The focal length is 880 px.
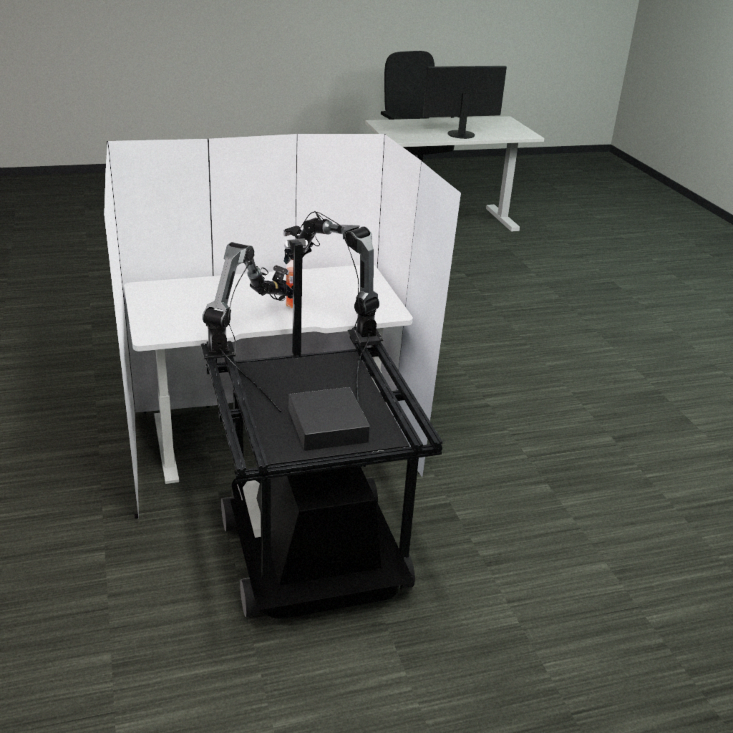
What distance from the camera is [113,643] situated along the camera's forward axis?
318.5 centimetres

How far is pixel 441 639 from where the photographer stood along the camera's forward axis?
10.758ft

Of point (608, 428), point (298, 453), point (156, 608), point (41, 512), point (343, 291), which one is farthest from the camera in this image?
point (608, 428)

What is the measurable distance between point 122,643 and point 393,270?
2.029 metres

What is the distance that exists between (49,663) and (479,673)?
1.525 metres

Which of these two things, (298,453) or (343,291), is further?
(343,291)

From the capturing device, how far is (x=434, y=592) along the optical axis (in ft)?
11.436

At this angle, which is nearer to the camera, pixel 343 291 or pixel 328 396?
pixel 328 396

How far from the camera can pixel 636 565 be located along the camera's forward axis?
3.680 metres

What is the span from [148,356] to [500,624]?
6.896 feet

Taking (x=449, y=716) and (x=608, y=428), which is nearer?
(x=449, y=716)

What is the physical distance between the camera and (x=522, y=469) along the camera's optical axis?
420.8 centimetres

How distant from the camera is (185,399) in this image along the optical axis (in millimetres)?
4468

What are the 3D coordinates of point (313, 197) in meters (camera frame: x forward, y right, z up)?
(4.133, -0.247, 0.796)

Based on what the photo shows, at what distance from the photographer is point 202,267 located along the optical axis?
412.7cm

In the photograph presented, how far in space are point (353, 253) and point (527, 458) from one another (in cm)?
131.5

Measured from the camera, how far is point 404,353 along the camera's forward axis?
13.571 feet

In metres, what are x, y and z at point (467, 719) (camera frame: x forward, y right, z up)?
(2.982, 0.343, -1.198)

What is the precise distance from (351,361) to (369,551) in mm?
755

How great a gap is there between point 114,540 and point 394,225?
6.116 feet

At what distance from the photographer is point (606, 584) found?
11.723 ft

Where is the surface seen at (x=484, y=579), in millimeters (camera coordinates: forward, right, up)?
(3562, 477, -862)

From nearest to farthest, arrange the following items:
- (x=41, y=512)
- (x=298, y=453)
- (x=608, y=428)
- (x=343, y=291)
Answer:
(x=298, y=453)
(x=41, y=512)
(x=343, y=291)
(x=608, y=428)
